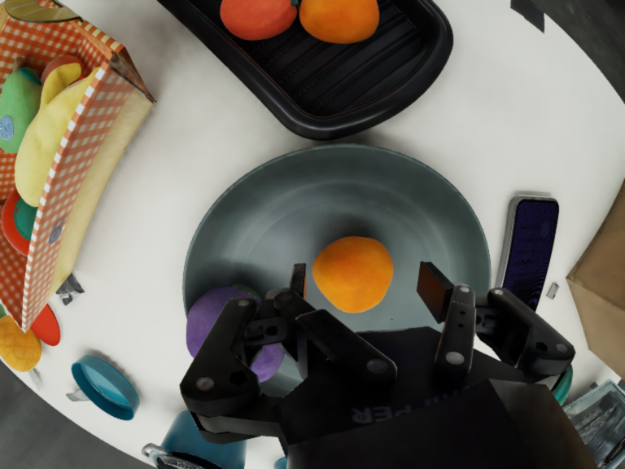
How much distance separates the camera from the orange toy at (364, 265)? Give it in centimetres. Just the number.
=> 17.0
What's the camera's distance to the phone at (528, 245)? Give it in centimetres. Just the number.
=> 20.5
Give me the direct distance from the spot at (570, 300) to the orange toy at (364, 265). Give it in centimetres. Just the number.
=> 32.5
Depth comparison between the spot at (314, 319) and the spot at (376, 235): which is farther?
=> spot at (376, 235)
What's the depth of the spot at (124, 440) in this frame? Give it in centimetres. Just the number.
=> 33.3
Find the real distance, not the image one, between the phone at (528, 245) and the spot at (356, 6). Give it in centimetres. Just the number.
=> 25.0
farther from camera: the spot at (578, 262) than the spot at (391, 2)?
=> Yes.
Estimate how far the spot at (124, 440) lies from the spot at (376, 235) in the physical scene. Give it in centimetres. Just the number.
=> 59.1
